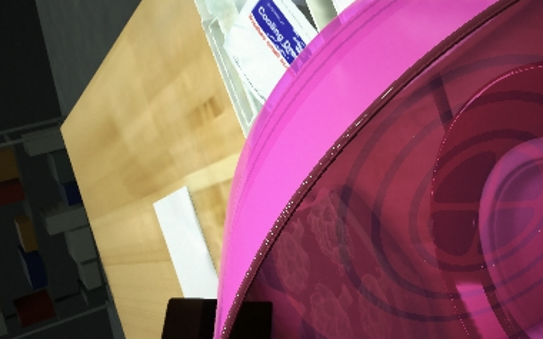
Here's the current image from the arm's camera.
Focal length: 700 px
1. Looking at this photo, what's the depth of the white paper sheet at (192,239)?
1113 mm
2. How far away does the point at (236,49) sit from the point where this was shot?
646 mm
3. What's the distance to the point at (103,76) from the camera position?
1336 mm
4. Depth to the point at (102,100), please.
1397 mm
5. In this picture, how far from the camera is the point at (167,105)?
1047 mm
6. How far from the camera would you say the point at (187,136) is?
1007 mm
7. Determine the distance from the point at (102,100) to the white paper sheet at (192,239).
432 mm
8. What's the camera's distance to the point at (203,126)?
941 mm
